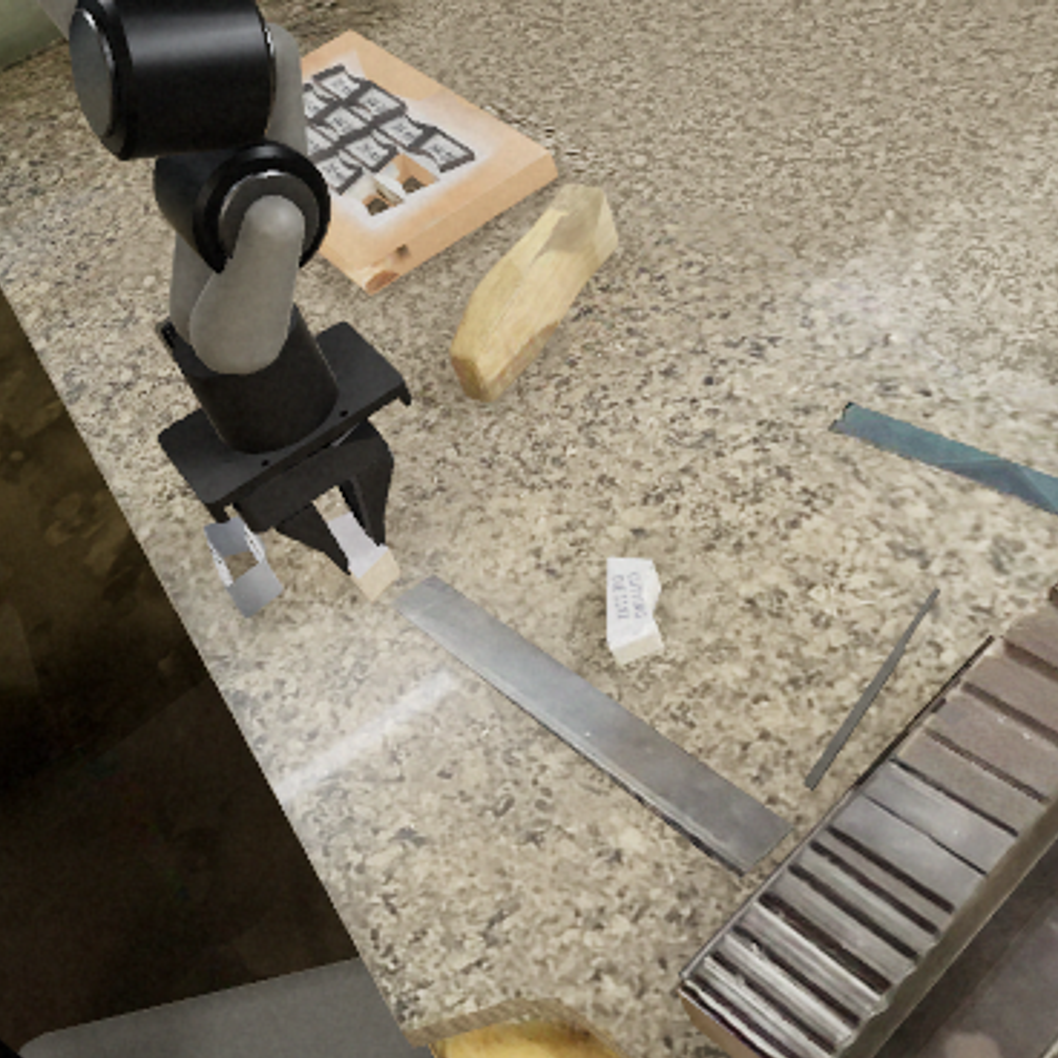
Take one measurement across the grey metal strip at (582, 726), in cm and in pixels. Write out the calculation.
Physical span ~ 2.9 cm
Opposite edges: (568, 746), (606, 695)
Apparent span = sqrt((606 - 568)**2 + (746 - 695)**2) = 64 px
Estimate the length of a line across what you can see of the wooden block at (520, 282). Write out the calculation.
Physical span ~ 4.7 cm
Opposite edges: (497, 263), (563, 316)
Apparent span = sqrt((563 - 497)**2 + (316 - 263)**2) = 85 px
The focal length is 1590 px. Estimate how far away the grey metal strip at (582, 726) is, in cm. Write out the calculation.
Depth = focal length * physical span / apparent span = 1590 * 2.9 / 64 = 72.0 cm
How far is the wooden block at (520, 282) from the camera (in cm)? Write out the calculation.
Depth = focal length * physical span / apparent span = 1590 * 4.7 / 85 = 87.9 cm
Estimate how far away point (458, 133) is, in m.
1.001
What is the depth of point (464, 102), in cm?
102.5
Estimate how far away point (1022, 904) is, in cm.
56.5
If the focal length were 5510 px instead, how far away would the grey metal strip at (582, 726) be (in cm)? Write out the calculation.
Depth = focal length * physical span / apparent span = 5510 * 2.9 / 64 = 249.7 cm
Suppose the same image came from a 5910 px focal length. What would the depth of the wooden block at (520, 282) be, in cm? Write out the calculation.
Depth = focal length * physical span / apparent span = 5910 * 4.7 / 85 = 326.8 cm
